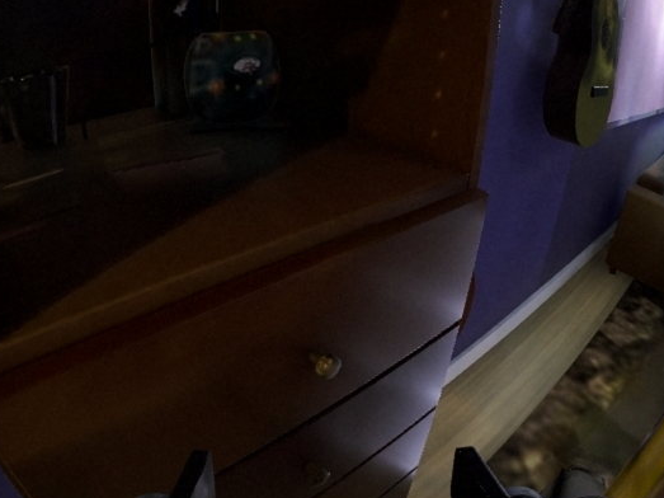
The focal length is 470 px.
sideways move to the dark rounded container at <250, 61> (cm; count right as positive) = -6.3
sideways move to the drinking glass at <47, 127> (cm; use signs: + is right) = -26.3
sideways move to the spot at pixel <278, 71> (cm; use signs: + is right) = -3.8
